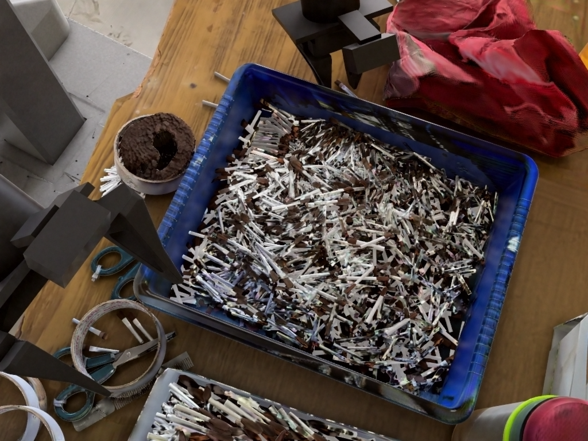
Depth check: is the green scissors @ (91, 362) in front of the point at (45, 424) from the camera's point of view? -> no
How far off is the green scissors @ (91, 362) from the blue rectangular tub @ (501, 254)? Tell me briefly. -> Roughly 39.8 cm in a straight line.
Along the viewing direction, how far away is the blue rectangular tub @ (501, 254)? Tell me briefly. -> Around 57.9 cm.
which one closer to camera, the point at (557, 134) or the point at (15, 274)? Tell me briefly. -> It's the point at (15, 274).
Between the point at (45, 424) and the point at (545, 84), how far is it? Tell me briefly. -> 55.6 cm or so.
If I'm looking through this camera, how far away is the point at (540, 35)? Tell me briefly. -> Around 60.1 cm.
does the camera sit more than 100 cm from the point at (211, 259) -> no
